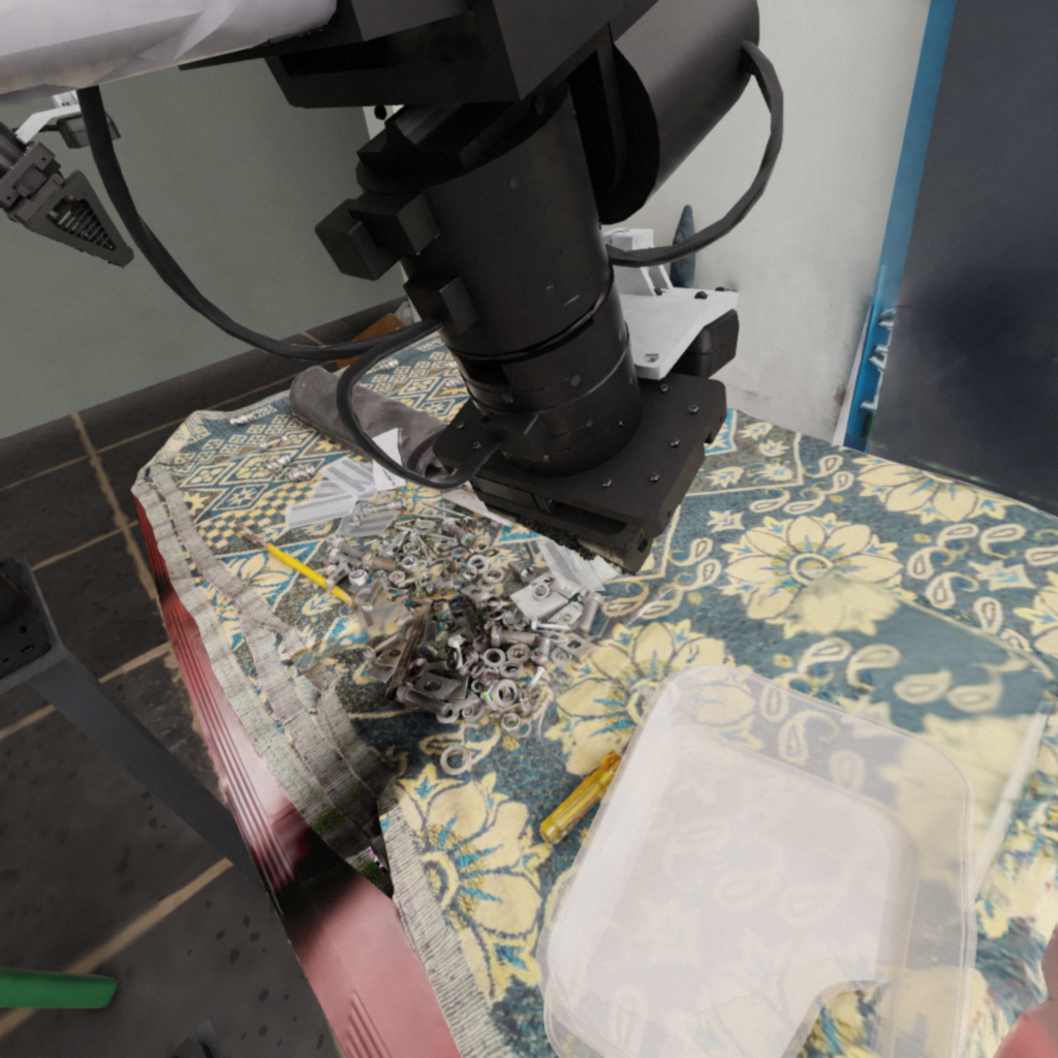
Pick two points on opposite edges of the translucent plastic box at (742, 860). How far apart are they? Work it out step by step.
Real size: about 20.4 cm
Edge pixels: (574, 860), (974, 860)
Size in pixels = 974 - 574 = 400 px
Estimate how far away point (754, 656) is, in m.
0.502
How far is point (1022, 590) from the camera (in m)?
0.525
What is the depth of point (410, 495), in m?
0.734
